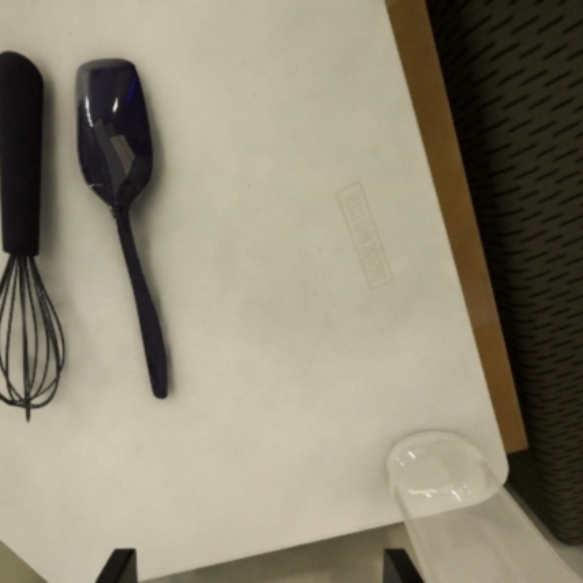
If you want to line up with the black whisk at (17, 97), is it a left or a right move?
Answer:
left
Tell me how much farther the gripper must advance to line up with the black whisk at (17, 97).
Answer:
85 millimetres
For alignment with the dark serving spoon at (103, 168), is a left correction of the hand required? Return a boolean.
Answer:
true
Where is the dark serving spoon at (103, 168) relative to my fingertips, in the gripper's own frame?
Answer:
left by 100 millimetres, then up by 177 millimetres, then forward by 88 millimetres
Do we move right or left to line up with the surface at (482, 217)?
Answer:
right
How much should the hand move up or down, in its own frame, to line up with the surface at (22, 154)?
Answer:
up by 188 millimetres
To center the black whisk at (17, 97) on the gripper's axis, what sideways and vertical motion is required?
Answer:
left by 149 millimetres, then up by 217 millimetres
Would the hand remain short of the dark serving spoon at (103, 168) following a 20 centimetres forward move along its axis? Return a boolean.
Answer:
false
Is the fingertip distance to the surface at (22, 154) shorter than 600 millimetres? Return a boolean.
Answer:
true
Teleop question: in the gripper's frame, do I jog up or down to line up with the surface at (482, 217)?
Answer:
up
